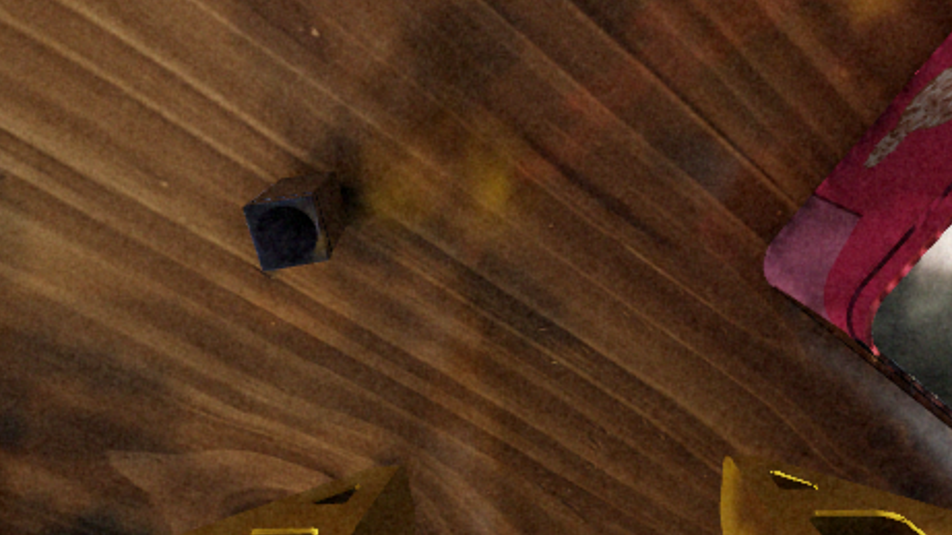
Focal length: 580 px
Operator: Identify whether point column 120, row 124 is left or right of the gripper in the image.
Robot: With the gripper as reference, point column 120, row 124 sits to the left.
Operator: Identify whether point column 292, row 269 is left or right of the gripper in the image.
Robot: With the gripper as reference, point column 292, row 269 sits to the left.
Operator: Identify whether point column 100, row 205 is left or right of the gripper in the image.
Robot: With the gripper as reference, point column 100, row 205 sits to the left.
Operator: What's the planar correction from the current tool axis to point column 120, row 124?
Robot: The sideways and vertical offset from the gripper's axis to point column 120, row 124 is 127 mm to the left and 37 mm up.
